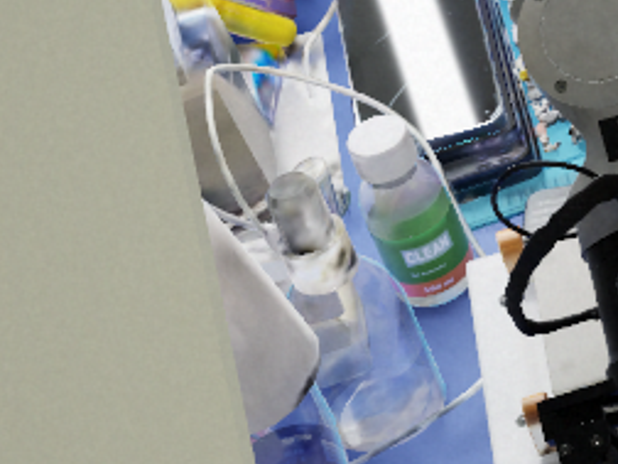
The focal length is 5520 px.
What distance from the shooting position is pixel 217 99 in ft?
9.74

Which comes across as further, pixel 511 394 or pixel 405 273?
pixel 405 273

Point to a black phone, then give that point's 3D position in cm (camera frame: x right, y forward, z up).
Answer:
(403, 30), at (5.2, 304.2, 11.1)

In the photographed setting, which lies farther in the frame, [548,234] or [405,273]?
[405,273]

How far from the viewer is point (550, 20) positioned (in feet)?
8.27

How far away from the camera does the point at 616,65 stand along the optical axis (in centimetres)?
251.0

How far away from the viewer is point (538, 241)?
2475mm

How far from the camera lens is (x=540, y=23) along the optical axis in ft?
8.27

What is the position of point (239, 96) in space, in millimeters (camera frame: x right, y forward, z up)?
(-38, 3021, 74)

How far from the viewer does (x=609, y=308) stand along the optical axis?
252.0 centimetres

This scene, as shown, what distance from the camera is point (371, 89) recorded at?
3010 mm

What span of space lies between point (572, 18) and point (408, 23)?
0.53 metres

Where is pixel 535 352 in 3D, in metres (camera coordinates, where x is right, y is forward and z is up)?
(0.111, 2.711, -0.059)

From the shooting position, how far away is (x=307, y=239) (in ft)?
9.10

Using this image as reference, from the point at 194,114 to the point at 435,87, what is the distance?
0.13 meters

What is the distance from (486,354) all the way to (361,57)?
0.35 meters

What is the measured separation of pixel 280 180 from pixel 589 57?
30.3 cm
